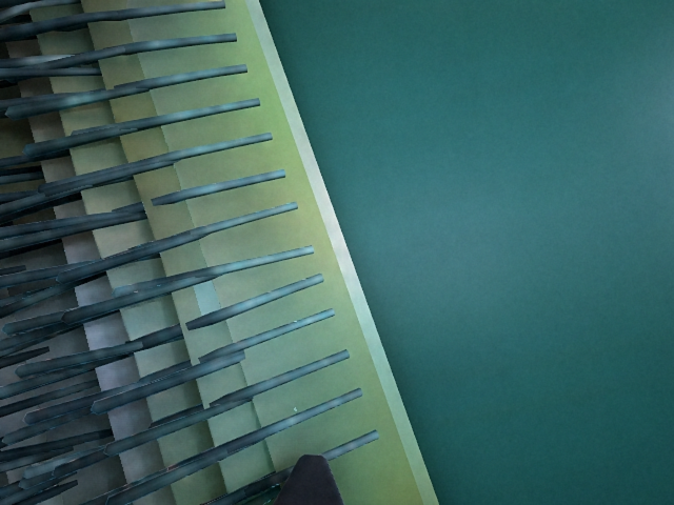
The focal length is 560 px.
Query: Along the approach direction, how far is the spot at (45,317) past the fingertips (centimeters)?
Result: 0.7cm
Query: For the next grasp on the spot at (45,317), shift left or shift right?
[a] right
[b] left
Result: b
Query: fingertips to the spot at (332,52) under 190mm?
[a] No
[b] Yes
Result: b
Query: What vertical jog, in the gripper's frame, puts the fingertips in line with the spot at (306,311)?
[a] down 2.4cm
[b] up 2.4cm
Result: b
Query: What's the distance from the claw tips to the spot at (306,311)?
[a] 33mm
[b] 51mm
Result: a
